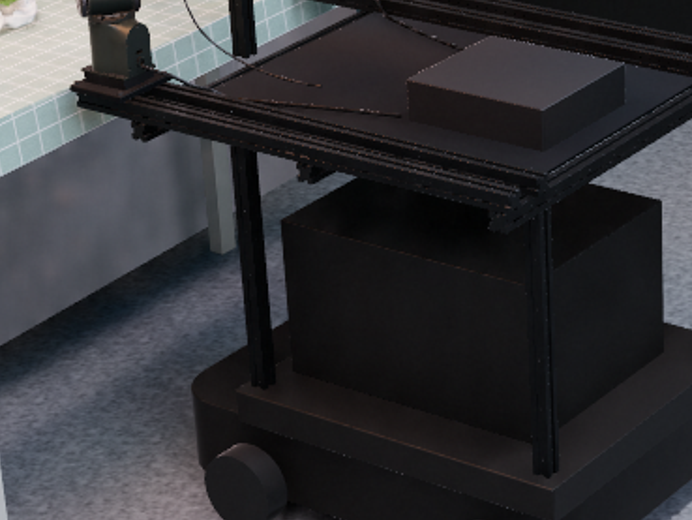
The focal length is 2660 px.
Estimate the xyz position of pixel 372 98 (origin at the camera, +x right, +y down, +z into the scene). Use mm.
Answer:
(42, -258, 4267)

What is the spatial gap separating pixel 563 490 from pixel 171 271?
5.220ft

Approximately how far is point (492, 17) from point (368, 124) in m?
0.46

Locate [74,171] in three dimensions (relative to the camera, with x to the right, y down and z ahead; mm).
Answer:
(-535, -174, 5284)

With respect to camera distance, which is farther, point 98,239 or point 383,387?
point 98,239

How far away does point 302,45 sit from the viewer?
452.7 centimetres

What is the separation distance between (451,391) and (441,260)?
0.743 feet

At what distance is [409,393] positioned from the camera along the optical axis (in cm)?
431.8

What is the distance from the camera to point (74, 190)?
529.6 centimetres

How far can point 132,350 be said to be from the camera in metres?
5.16

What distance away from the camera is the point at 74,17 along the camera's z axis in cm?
466.0

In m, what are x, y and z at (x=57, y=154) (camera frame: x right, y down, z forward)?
(-0.563, -0.205, 5.233)

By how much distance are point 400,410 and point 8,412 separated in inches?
37.42

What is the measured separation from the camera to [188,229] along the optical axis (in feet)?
18.43

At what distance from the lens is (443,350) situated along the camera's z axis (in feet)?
13.89

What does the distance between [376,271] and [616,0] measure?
2133mm

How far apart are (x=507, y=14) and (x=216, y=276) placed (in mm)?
1121

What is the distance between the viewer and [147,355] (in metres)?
5.13

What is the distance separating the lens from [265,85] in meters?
4.35
